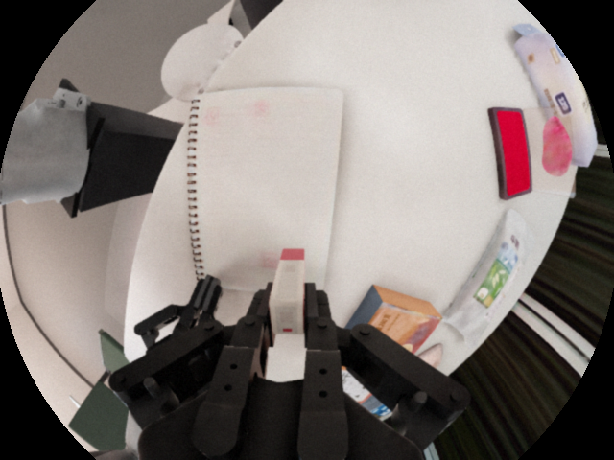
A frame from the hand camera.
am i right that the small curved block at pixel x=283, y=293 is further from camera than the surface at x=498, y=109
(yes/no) no
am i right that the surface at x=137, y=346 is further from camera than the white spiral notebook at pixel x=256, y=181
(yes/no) yes
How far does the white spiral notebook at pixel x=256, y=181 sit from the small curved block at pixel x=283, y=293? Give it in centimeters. 13 cm
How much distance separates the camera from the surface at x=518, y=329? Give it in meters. 0.28 m
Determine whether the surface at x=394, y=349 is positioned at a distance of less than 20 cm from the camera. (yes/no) yes
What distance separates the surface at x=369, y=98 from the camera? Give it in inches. 7 in
